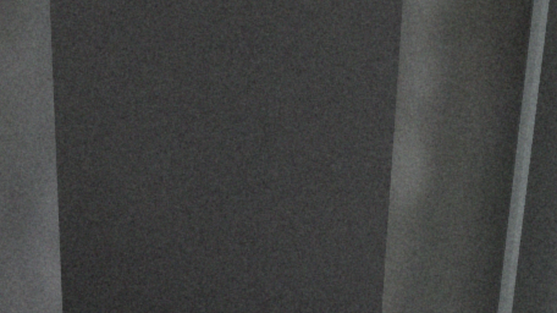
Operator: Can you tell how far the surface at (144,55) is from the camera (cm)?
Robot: 5.5 cm
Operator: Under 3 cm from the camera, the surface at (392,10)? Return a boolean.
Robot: False
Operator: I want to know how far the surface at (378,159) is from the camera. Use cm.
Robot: 5.8 cm
